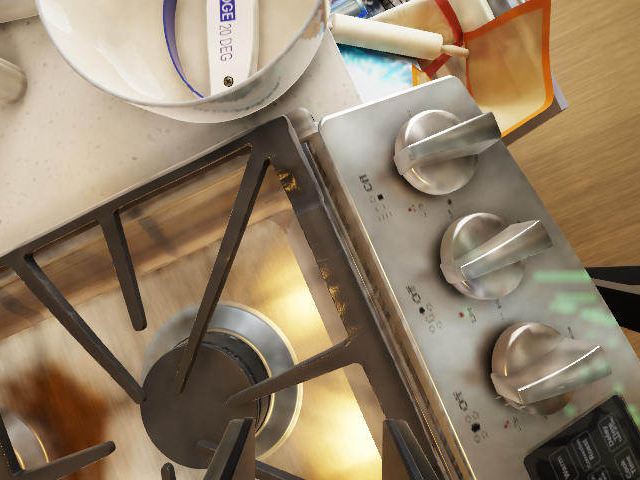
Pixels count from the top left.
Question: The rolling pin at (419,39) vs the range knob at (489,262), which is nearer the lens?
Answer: The range knob

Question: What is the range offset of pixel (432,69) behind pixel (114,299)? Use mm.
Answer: 650mm

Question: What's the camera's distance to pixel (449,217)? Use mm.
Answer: 227mm

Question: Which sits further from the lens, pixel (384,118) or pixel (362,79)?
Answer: Pixel (362,79)

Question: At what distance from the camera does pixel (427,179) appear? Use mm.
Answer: 210mm

